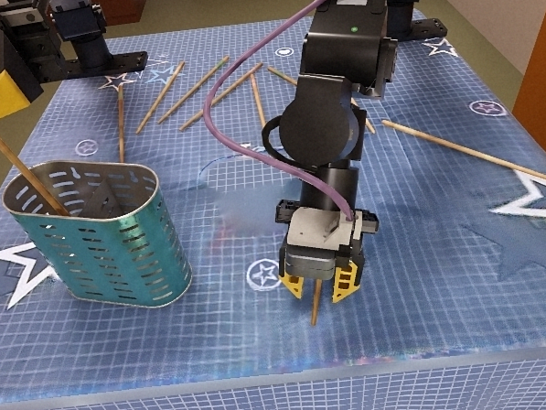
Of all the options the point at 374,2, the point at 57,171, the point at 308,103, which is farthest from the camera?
the point at 57,171

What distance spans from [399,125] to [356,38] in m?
0.30

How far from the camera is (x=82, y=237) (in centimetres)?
40.6

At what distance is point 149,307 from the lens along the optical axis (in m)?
0.48

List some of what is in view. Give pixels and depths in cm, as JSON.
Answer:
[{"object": "teal chopstick holder", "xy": [144, 272], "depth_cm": 43.6}, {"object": "wooden chopstick", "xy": [25, 170], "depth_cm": 38.8}]

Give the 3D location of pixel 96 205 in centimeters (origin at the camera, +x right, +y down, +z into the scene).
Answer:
(-17.9, 0.0, 44.2)

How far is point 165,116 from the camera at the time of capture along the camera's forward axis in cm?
74.5

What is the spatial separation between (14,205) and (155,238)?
147mm

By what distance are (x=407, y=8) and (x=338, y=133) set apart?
629 millimetres

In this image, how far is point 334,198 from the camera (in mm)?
333

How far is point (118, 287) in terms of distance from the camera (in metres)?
0.46

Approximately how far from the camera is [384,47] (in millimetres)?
389

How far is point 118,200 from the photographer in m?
0.48

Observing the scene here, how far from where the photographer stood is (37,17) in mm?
368

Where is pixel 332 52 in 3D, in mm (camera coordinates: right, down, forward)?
(54, -138, 393)

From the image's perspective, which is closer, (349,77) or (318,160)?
(318,160)

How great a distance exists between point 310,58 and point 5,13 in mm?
261

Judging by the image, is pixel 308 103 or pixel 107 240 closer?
pixel 308 103
